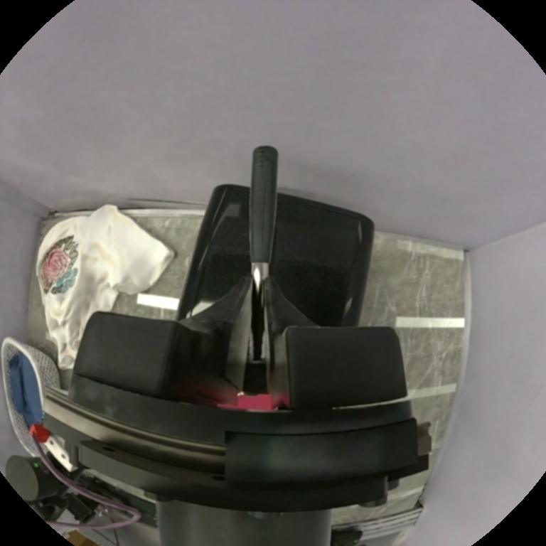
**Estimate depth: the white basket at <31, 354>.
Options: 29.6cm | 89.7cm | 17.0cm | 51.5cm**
29.6cm

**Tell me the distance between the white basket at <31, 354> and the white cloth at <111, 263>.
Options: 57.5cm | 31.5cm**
31.5cm

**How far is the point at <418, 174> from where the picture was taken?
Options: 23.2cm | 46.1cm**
23.2cm

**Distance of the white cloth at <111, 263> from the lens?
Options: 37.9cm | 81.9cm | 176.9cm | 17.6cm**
37.9cm

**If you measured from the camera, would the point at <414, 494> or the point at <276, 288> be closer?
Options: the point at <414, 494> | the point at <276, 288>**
the point at <276, 288>

